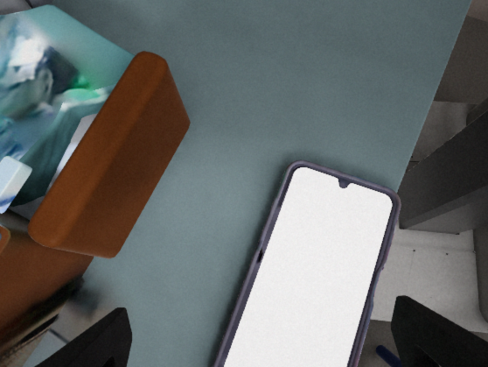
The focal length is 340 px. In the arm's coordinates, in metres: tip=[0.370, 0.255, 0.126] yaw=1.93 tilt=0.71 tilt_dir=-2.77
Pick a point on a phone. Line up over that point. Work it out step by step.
Phone: pixel (331, 211)
Spot straight below the gripper: (257, 302)
Error right in the image ≈ 0.051 m
Error up in the image ≈ 0.056 m
Image right, in the arm's axes = (cos(yaw), sin(yaw)) = (cos(1.93), sin(1.93)) = (-0.352, 0.936)
Image up, in the arm's axes = (-sin(yaw), cos(yaw)) = (-0.936, -0.352)
Move = error right × image right + error up × image up = 0.051 × (-0.352, 0.936) + 0.056 × (-0.936, -0.352) = (-0.070, 0.028) m
Goal = tip + move = (0.370, 0.255) + (-0.070, 0.028) = (0.300, 0.283) m
Distance to move = √((-0.070)² + 0.028²) = 0.075 m
Lined up already (within 0.02 m)? 0.075 ≥ 0.02, so no
